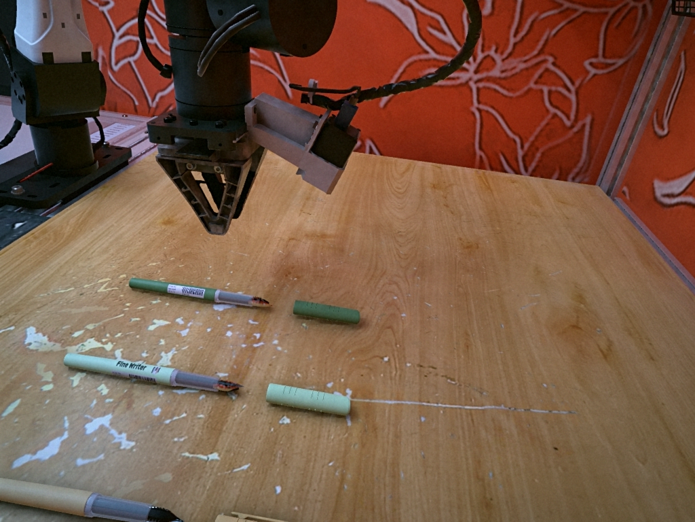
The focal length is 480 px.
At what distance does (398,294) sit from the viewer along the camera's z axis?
470mm

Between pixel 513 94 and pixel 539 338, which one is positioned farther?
pixel 513 94

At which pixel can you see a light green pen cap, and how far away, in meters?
(341,407), 0.327 meters

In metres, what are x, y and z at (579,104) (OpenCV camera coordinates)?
(0.382, -0.257, 0.794)

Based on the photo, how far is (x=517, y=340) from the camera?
0.428 m

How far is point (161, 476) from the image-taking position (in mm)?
282

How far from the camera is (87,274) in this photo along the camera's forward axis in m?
0.444

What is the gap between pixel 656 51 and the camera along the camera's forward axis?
2.345ft

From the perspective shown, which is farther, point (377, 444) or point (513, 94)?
point (513, 94)

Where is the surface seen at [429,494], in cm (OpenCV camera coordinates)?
(4.9, 14.0, 29.0)

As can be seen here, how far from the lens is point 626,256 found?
23.44 inches

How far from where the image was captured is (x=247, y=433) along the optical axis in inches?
12.33

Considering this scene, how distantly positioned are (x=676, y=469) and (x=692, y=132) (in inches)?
19.87

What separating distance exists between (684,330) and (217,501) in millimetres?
452

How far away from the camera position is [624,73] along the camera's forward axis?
76.3 cm

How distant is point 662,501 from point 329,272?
1.044ft

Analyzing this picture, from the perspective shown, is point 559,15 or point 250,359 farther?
point 559,15

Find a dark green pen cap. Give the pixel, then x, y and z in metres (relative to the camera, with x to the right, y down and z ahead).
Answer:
[307, 310], at (-0.034, 0.042, 0.415)

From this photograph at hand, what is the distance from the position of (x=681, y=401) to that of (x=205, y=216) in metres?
0.413
